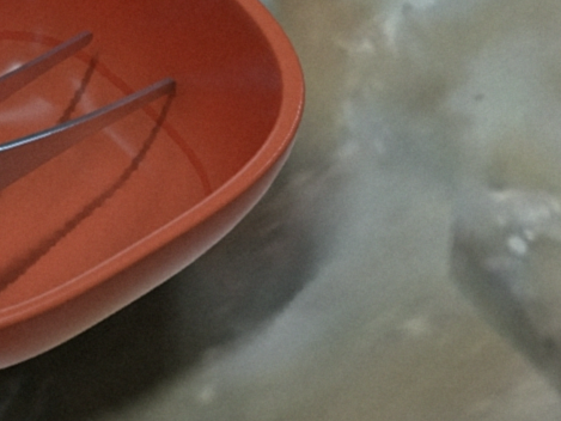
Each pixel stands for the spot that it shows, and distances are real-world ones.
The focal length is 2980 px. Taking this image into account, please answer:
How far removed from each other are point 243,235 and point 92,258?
0.085 ft

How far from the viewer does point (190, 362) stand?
18.52 inches

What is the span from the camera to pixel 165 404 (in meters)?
0.465

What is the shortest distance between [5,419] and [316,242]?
6.1 centimetres

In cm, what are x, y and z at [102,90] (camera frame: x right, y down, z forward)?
(-3.0, -2.0, 49.8)

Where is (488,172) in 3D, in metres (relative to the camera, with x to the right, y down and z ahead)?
(0.035, -0.006, 0.497)

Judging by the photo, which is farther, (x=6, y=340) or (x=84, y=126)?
(x=84, y=126)

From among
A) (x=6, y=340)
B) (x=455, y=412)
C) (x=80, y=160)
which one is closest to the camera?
(x=6, y=340)

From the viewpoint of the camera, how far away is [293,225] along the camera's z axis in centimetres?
49.0

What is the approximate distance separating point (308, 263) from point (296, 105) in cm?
3.8

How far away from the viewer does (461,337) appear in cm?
47.4

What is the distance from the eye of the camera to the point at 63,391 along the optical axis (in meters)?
0.467

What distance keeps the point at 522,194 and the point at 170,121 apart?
2.35 inches

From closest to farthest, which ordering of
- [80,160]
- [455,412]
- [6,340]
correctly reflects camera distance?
1. [6,340]
2. [455,412]
3. [80,160]

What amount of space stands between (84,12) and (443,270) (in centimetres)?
7.5

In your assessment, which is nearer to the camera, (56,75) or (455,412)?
(455,412)

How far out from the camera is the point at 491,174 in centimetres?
49.7

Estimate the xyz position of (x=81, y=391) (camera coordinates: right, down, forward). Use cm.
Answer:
(-3.1, 2.8, 46.7)

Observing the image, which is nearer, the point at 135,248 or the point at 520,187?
the point at 135,248

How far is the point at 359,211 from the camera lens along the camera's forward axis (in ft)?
1.613

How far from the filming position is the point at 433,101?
508 mm

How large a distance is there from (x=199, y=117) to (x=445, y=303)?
50 mm

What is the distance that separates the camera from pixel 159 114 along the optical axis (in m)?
0.491
